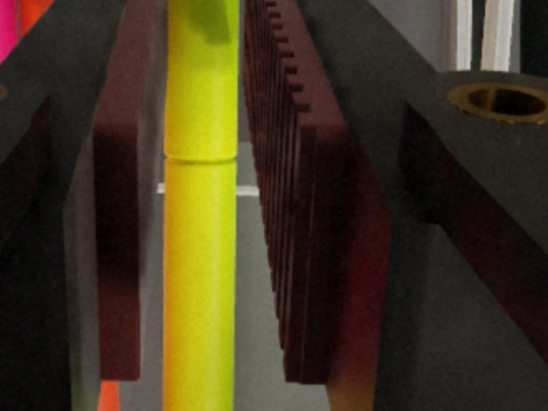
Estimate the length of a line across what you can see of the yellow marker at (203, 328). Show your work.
True size: about 1.1 cm
Opposite edges: (163, 328), (234, 328)
Size in the image = 234 - 163 = 71 px
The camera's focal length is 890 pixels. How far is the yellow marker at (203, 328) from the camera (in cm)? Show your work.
Distance from the camera = focal length * true size / size in the image = 890 * 1.1 / 71 = 13.8 cm
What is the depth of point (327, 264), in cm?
6.3
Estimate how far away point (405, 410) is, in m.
0.049
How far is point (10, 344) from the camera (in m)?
0.048
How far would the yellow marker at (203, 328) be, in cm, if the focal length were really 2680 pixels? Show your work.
Distance from the camera = focal length * true size / size in the image = 2680 * 1.1 / 71 = 41.5 cm
